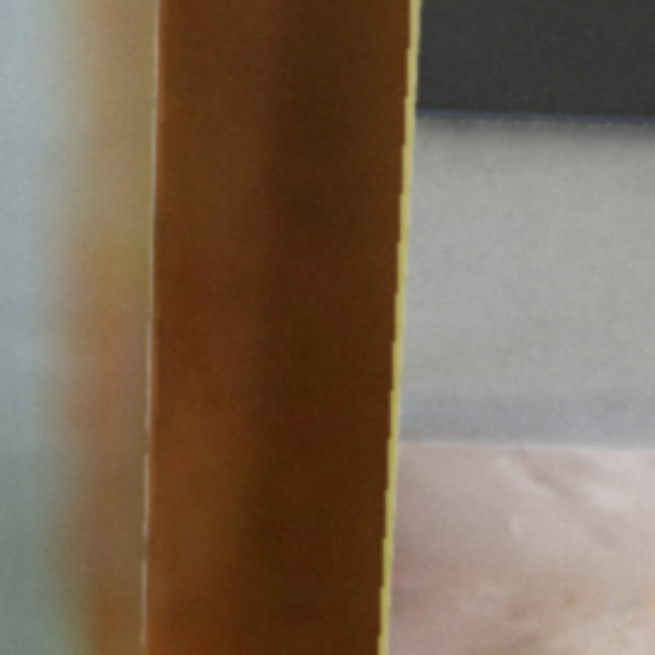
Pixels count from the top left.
The surface at (183, 42) further away than the surface at (629, 294)?

no

The surface at (226, 389) further away than the surface at (500, 435)?

no

The surface at (491, 47) further away than the surface at (180, 149)?

yes

Can you estimate how far the surface at (629, 294) is from the surface at (226, 389)?

about 0.573 m

